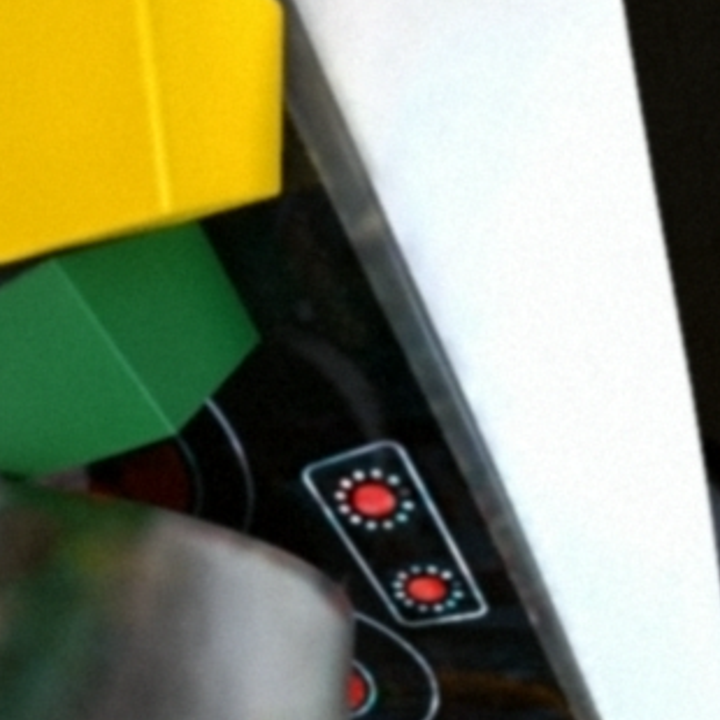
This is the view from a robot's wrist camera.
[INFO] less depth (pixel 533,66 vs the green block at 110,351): green block at 110,351
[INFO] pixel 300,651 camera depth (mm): 66
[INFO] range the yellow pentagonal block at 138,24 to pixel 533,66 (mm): 60
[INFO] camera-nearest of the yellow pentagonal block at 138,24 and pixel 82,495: yellow pentagonal block at 138,24
